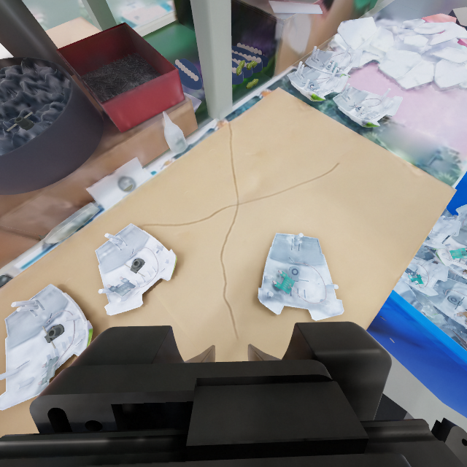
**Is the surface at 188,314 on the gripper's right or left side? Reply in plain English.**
To center on the surface at 188,314, the arm must translate left.

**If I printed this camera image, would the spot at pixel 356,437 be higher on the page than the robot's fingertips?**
No.

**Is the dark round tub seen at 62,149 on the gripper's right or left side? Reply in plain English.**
To center on the dark round tub seen at 62,149, the arm must translate left.

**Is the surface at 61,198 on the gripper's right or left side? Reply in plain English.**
To center on the surface at 61,198, the arm must translate left.

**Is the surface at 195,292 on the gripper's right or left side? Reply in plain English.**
To center on the surface at 195,292, the arm must translate left.

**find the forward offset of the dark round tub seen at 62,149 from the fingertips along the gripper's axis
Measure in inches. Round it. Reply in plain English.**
Projected onto the approach axis, the distance from the fingertips to the dark round tub seen at 62,149 comes to 5 in.

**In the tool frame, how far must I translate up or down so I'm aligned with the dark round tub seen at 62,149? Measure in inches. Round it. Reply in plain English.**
The up/down move of the end effector in its own frame that lines it up with the dark round tub seen at 62,149 is 7 in up.

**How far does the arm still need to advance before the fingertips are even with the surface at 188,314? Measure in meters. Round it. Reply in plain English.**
The forward offset of the surface at 188,314 from the gripper's fingertips along the gripper's axis is 0.07 m.

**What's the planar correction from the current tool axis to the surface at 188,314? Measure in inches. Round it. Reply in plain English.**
In the gripper's own frame, pointing the fingers straight at the surface at 188,314 calls for a shift of 2 in left and 1 in down.

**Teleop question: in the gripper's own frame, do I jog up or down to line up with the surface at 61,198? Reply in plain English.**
To aim directly at the surface at 61,198, the end effector must shift, in its own frame, up.

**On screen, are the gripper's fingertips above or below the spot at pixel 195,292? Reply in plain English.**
The gripper's fingertips appear below the spot at pixel 195,292 in the photo.

